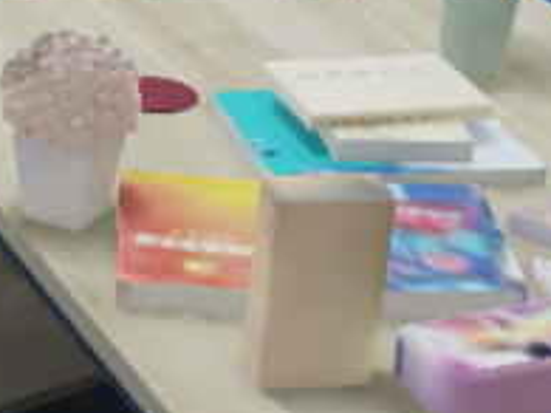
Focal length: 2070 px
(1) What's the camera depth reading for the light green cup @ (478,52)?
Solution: 2.12 m
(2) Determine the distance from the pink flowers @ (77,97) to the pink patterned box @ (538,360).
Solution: 0.43 m
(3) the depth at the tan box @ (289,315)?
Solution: 1.51 m
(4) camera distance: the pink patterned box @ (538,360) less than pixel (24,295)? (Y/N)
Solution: Y
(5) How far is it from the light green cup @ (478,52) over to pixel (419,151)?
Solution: 0.26 m
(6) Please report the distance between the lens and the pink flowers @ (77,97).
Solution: 1.67 m
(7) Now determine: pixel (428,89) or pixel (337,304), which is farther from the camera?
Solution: pixel (428,89)
